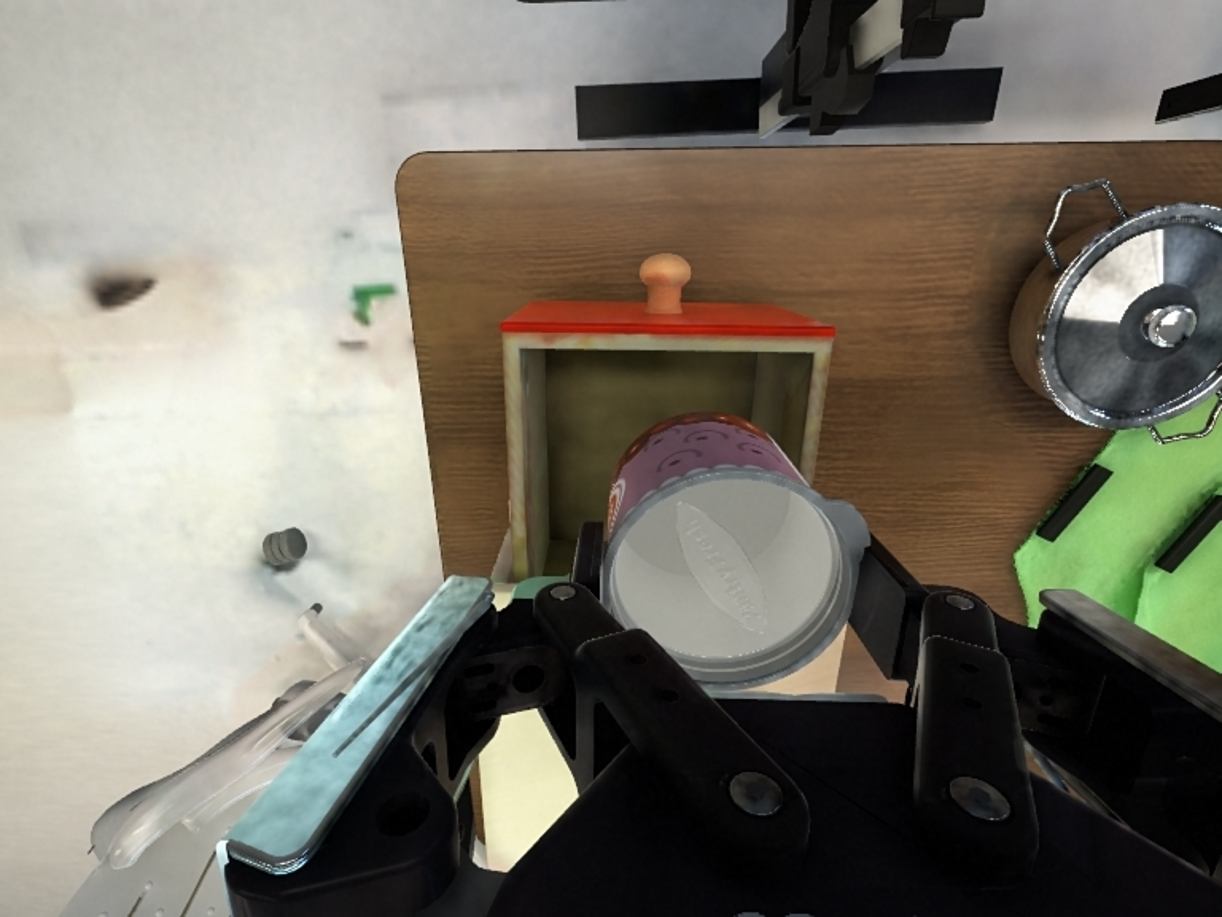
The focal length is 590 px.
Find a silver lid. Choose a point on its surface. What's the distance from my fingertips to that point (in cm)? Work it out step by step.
Where the fingertips would meet: pixel (717, 547), depth ≈ 16.8 cm
Silver lid: pixel (1140, 355), depth ≈ 26.5 cm
Forward = object depth - fingertip depth = 26.5 - 16.8 = 9.7 cm
Right of the fingertips ≈ 20.8 cm
Down from the fingertips ≈ -7.1 cm
Straight-line distance = √(forward² + right² + down²) = √(9.7² + 20.8² + (-7.1)²) = 24.0 cm
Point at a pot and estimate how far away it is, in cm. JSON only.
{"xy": [1036, 303], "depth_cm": 27.3}
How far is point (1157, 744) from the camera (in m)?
0.091
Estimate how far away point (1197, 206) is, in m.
0.245
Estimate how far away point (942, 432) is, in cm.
31.5
